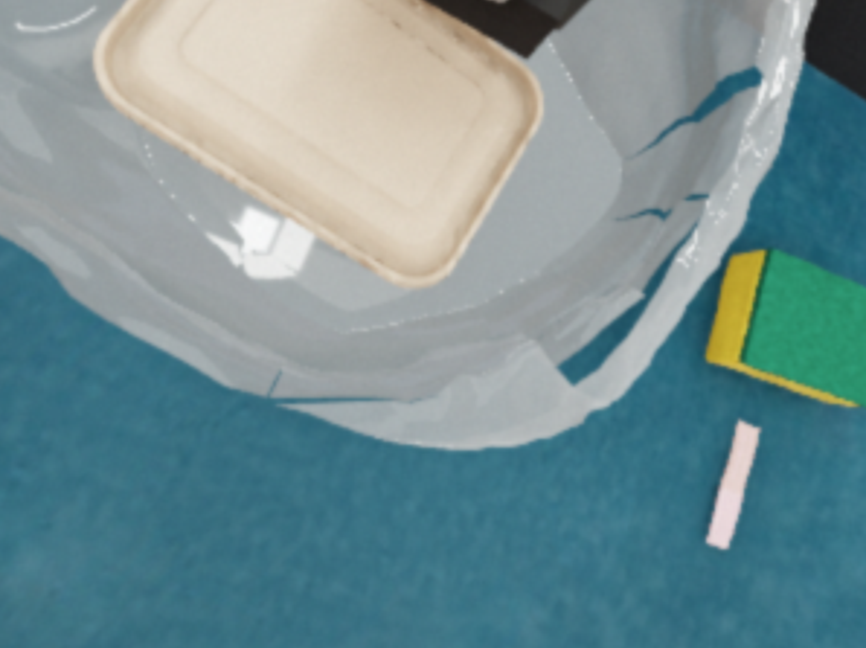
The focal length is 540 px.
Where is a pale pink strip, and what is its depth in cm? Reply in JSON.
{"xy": [739, 446], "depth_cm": 33.2}
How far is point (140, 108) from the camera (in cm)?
22.3
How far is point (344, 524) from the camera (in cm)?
27.3
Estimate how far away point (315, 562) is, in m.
0.268
